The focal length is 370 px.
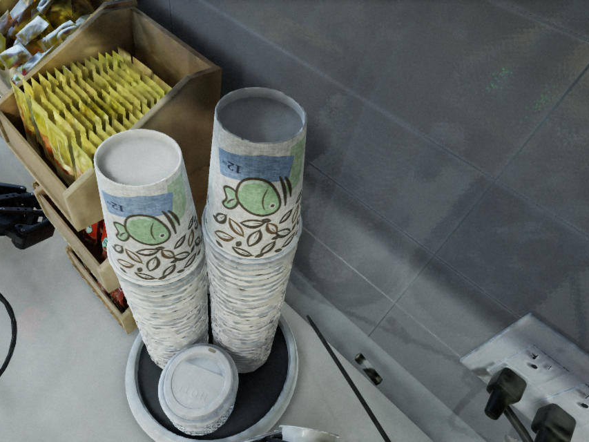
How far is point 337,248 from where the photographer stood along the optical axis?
464 mm

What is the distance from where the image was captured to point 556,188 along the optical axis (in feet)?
0.850

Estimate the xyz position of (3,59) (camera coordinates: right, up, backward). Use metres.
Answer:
(-0.352, 0.195, -0.441)

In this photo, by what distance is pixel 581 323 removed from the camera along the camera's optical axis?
0.297 m

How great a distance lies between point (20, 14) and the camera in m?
0.467

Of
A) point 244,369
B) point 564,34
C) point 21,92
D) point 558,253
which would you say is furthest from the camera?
point 244,369

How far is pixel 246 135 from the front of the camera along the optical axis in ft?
0.767

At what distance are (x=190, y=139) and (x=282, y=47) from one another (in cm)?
13.8

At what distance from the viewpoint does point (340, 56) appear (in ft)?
1.054

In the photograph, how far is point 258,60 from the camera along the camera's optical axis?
0.390 m

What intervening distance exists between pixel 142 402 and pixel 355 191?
39.5cm

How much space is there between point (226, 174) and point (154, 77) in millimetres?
245

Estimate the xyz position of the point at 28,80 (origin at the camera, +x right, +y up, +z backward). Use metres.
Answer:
(-0.286, 0.151, -0.393)

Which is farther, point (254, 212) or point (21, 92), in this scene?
point (21, 92)

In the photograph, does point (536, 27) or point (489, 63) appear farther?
point (489, 63)

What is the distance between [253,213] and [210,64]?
0.204 m

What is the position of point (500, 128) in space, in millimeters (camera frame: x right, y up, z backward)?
(145, 65, -264)

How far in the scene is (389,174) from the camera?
350 millimetres

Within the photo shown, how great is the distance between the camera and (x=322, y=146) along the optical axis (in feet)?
1.283

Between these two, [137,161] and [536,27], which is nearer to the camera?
[536,27]

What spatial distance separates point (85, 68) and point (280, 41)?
0.225 m

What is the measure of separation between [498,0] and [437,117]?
8.3 centimetres

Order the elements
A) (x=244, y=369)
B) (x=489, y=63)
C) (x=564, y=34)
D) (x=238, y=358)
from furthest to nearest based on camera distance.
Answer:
(x=244, y=369) > (x=238, y=358) > (x=489, y=63) > (x=564, y=34)
